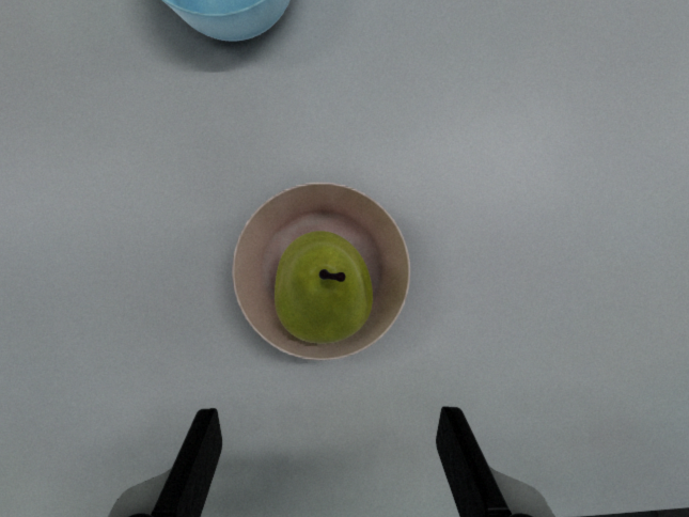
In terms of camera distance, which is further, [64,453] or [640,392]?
[640,392]

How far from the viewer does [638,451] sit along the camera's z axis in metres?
0.28

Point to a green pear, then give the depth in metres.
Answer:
(315,291), 0.178 metres

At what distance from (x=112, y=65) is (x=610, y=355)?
463 millimetres

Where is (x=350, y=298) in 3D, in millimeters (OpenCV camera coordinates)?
(3, 23, 187)

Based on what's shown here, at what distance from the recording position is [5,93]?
0.839ft

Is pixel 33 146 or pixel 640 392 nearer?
pixel 33 146

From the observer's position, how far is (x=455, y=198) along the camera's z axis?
275 mm

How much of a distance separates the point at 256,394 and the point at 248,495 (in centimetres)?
8.2

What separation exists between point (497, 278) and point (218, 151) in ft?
0.81

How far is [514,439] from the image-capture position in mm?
274

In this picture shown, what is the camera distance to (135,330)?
0.26 metres

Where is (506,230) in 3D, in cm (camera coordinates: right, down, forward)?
(13.0, -2.2, 27.7)

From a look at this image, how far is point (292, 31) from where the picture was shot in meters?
0.27

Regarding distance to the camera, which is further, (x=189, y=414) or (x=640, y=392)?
(x=640, y=392)

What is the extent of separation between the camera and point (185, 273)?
261mm

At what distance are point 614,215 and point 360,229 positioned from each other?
8.09 inches

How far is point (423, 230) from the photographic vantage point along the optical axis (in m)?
0.27
